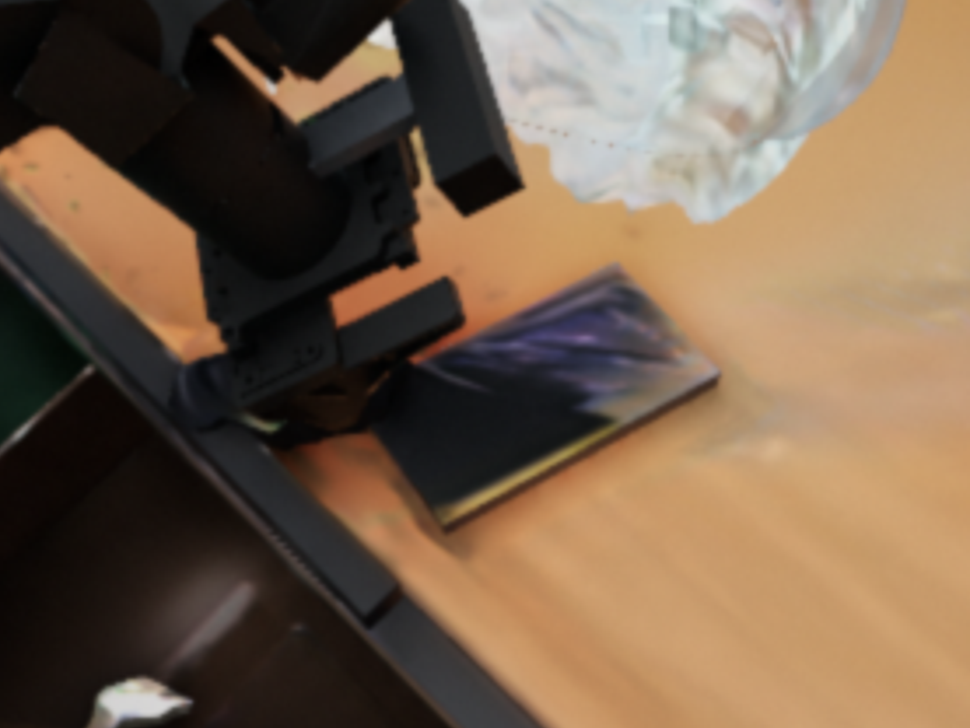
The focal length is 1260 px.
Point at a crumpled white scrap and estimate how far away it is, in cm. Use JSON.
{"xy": [127, 705], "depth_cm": 77.7}
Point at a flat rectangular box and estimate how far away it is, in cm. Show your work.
Pixel: (537, 421)
Edges: (396, 468), (669, 318)
Span in pixels = √((669 - 396)² + (468 - 318)²) = 311 px
Actual span ≈ 15.9 cm
Distance from the camera = focal length · actual span / span in pixels = 1260 · 15.9 / 311 = 64.4 cm
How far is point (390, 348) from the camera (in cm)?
49.5
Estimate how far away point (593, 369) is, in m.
0.622
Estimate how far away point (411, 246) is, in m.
0.490
